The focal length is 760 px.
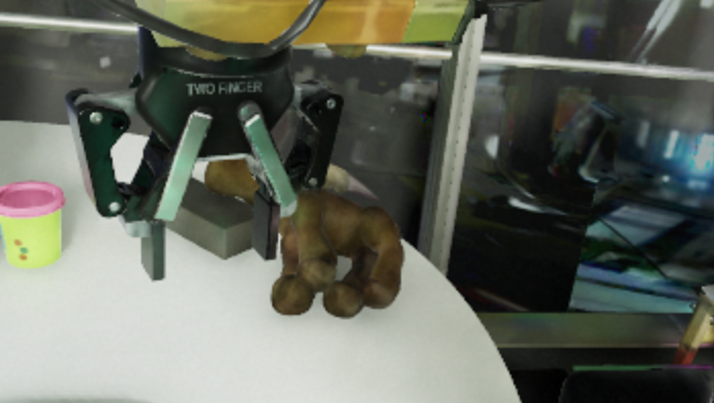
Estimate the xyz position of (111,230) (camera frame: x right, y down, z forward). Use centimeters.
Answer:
(-21.3, 2.5, 67.9)

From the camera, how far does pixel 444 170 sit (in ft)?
6.872

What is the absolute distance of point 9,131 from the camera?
0.856 m

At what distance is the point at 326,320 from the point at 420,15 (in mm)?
311

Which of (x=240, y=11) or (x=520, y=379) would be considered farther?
(x=520, y=379)

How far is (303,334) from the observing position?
56.1 centimetres

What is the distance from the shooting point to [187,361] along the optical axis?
52.3 centimetres

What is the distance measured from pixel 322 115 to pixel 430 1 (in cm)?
12.0

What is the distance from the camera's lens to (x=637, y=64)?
210.8cm

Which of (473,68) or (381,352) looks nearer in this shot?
(381,352)

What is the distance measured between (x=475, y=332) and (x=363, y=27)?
33.0cm

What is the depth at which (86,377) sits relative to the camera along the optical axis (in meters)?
0.500

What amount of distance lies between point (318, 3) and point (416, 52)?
5.900 feet

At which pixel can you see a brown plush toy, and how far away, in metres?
[375, 232], 0.627 metres

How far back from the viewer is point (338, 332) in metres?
0.567

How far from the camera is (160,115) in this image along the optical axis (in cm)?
38.2

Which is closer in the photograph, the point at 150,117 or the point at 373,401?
the point at 150,117

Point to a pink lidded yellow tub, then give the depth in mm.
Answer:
[43,244], 605 mm

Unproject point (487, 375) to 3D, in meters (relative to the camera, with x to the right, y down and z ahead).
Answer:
(0.094, 0.125, 0.534)
